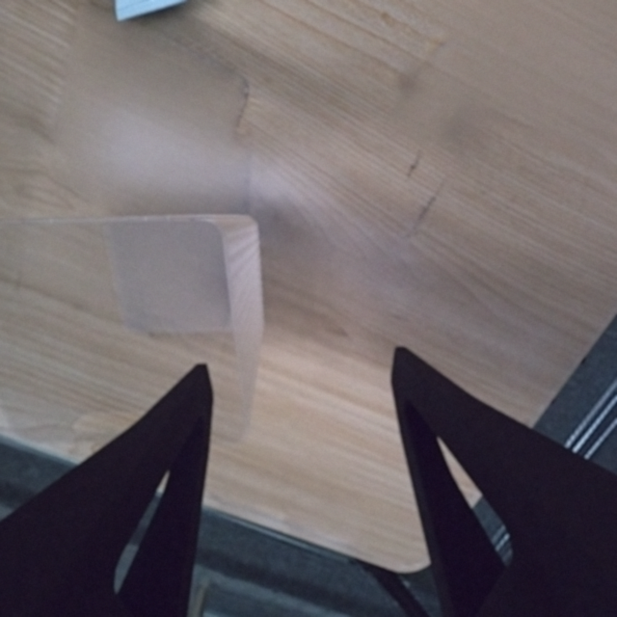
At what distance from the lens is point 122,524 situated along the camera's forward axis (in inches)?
2.37

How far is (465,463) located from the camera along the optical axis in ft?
0.233

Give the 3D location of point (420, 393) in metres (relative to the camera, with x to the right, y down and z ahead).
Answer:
(0.026, 0.020, 0.091)

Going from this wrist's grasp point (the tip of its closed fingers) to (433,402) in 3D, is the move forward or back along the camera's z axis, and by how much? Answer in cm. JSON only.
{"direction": "back", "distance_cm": 3.2}

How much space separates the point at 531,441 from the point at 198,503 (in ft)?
0.256

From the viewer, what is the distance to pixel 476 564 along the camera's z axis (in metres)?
0.086

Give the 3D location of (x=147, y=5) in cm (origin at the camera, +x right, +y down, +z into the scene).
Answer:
(-8.1, -15.3, 19.7)

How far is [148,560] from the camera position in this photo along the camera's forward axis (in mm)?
88

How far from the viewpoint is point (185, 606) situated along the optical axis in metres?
0.089

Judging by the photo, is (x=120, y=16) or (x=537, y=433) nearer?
(x=537, y=433)

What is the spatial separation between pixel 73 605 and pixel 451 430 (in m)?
0.064

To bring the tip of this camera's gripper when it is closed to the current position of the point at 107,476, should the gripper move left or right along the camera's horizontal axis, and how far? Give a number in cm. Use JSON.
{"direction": "left", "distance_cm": 3.0}

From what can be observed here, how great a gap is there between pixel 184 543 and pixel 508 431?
7.4 centimetres

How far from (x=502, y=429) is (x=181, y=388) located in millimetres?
70

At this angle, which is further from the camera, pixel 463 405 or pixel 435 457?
pixel 435 457

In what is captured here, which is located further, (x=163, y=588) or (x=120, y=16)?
(x=120, y=16)

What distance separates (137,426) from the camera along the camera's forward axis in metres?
0.078

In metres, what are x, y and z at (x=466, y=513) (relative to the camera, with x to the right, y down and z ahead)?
(0.037, 0.048, 0.091)

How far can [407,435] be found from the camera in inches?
4.07

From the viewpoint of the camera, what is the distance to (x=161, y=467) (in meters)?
0.075

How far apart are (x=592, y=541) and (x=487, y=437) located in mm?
22

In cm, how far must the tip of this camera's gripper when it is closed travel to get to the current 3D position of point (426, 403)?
4.0

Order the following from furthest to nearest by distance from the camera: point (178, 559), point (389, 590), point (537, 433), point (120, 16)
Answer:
point (389, 590), point (120, 16), point (178, 559), point (537, 433)

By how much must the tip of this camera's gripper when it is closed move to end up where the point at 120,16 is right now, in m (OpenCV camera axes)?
(-0.094, -0.167, 0.084)

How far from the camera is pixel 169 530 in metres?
0.091

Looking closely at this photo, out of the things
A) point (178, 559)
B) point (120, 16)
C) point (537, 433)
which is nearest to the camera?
point (537, 433)
